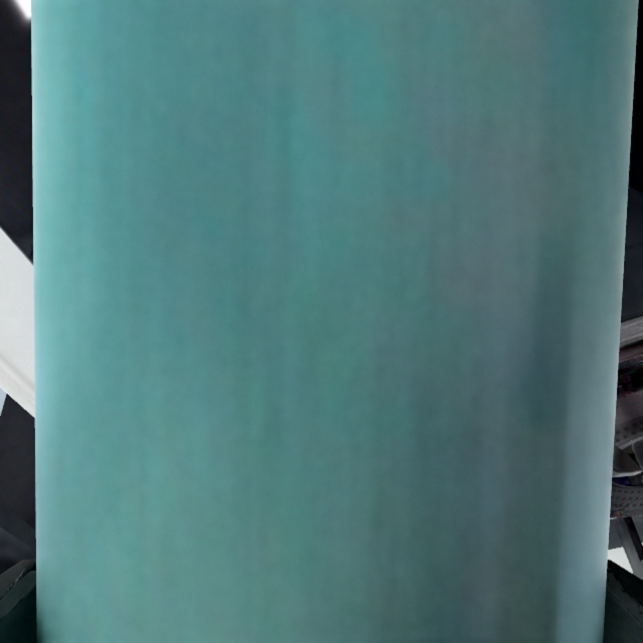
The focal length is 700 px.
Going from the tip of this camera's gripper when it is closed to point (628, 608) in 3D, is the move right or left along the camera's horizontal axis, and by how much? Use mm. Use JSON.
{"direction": "right", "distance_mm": 34}

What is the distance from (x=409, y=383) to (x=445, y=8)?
0.03 m

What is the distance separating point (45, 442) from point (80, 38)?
3.9cm

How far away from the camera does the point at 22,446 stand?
534 millimetres

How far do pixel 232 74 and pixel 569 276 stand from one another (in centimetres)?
3.4

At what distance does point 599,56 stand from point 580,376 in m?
0.03

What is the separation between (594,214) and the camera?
6.4 centimetres

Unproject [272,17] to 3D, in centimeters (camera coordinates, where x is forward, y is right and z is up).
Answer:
(5.4, -0.4, 2.3)

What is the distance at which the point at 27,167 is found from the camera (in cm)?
24.4

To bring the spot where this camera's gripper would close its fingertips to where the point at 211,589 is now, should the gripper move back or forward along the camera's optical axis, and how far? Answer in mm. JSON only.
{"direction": "back", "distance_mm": 35}

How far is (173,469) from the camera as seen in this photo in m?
0.06

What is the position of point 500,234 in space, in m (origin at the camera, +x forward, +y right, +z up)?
(0.058, 0.015, 0.007)

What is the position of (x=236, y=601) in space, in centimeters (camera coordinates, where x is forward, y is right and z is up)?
(5.7, -0.7, -2.3)

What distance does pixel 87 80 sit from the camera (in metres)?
0.06

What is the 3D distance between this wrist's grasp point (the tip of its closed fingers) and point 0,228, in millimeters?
230

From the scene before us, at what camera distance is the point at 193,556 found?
0.191ft

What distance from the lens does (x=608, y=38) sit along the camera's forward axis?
0.06 m

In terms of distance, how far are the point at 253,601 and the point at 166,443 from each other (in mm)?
15

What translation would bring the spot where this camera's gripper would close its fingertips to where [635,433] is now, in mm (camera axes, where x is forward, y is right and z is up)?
(265, 160, -20)

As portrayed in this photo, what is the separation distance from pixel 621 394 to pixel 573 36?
0.33m

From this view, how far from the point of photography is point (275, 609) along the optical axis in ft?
0.19

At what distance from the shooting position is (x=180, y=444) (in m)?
0.06
